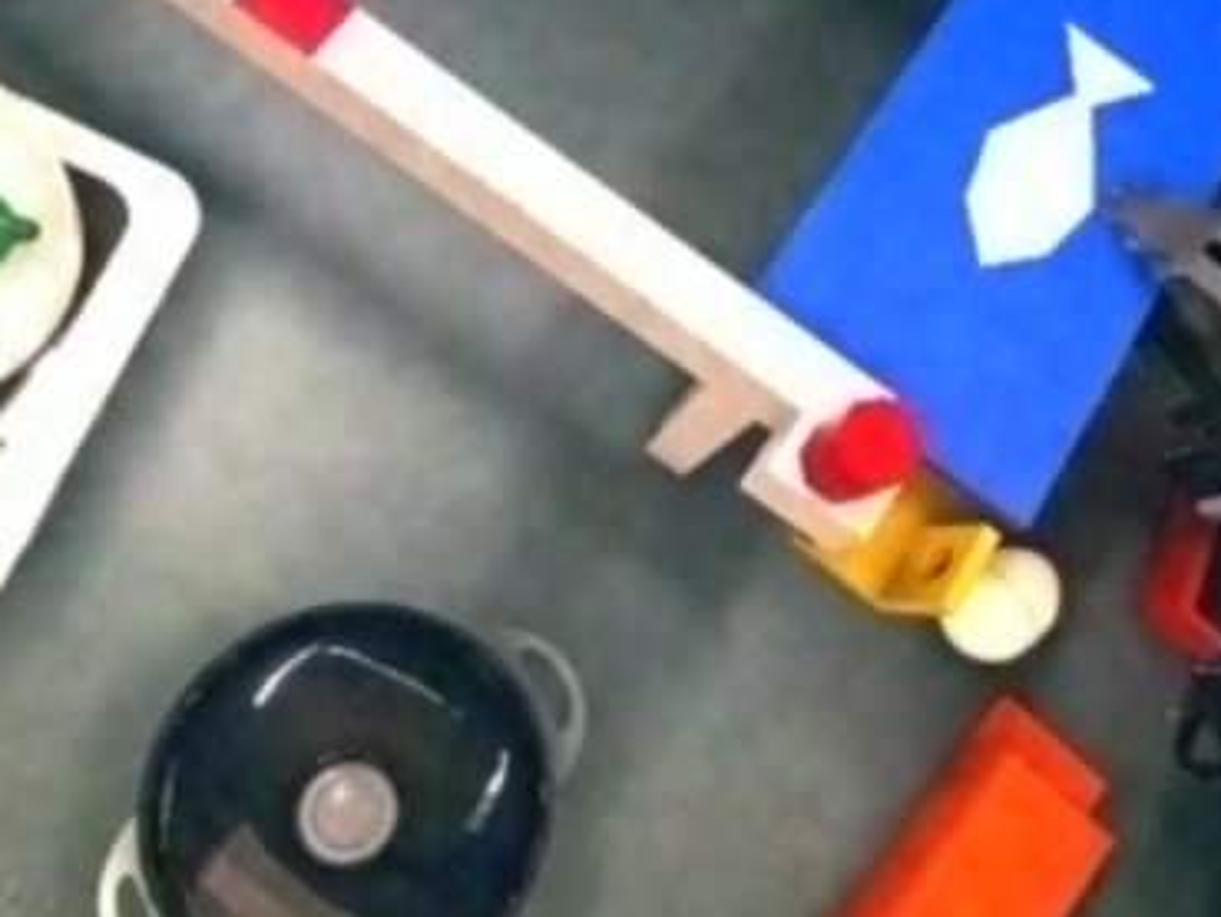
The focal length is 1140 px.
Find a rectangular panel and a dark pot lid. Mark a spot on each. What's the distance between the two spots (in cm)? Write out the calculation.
Rectangular panel: at (1034, 127), depth ≈ 35.7 cm
Dark pot lid: at (286, 756), depth ≈ 32.6 cm
Offset in the image plane ≈ 29.2 cm
Depth offset = 35.7 - 32.6 = 3.1 cm
Straight-line distance = sqrt(offset in the image plane^2 + depth offset^2) = sqrt(29.2^2 + 3.1^2) = 29.4 cm
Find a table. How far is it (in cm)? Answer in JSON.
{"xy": [756, 362], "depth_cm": 31.5}
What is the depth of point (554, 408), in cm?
43.5
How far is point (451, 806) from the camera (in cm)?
33.3
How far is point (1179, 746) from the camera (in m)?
0.351
